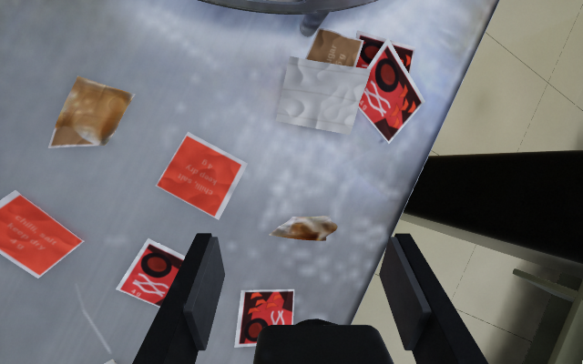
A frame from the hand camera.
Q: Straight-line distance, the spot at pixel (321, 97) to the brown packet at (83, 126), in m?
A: About 0.177m.
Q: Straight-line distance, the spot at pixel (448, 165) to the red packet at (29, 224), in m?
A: About 0.679m.
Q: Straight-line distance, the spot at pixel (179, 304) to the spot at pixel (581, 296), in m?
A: About 1.608m.
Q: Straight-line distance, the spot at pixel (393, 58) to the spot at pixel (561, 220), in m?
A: About 0.350m.
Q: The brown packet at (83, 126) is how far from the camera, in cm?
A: Somewhere near 18.6cm.
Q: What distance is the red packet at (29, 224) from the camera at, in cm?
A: Roughly 18.4cm.
